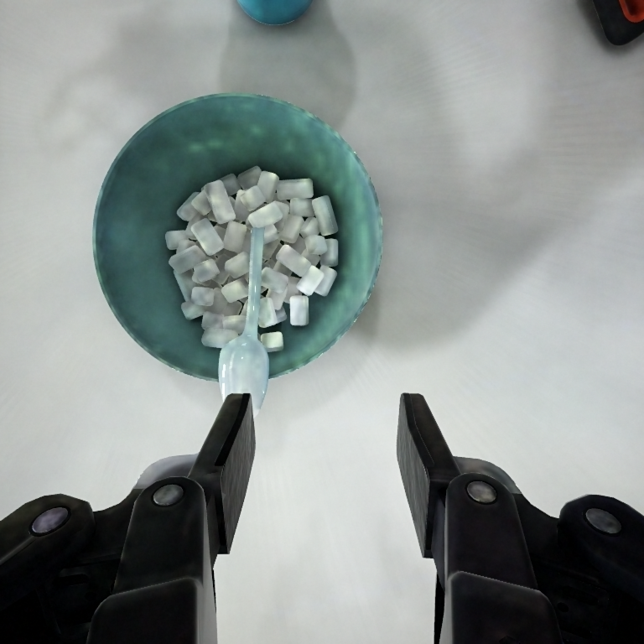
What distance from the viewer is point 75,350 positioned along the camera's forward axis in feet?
1.02

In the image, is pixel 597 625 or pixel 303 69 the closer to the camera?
pixel 597 625

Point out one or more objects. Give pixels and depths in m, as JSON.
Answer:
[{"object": "plastic spoon", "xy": [253, 361], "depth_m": 0.239}]

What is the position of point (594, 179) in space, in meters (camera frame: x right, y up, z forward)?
(0.204, 0.107, 0.302)

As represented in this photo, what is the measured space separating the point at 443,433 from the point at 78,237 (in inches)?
12.55

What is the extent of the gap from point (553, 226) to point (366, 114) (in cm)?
16.3

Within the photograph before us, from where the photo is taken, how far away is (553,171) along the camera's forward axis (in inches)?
11.86

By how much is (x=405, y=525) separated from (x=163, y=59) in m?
0.40

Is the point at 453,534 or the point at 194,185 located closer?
the point at 453,534

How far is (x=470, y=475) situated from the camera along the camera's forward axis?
0.258 ft

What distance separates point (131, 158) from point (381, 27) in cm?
20.2

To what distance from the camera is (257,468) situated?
32.0 centimetres

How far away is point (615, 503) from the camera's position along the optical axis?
7.1 centimetres

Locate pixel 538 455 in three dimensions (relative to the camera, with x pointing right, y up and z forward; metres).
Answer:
(0.172, -0.106, 0.319)

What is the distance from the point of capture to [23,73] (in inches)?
11.62

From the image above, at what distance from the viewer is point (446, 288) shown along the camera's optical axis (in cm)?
30.8

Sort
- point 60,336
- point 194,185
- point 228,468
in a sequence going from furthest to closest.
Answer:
point 60,336 > point 194,185 > point 228,468

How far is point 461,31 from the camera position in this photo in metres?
0.29
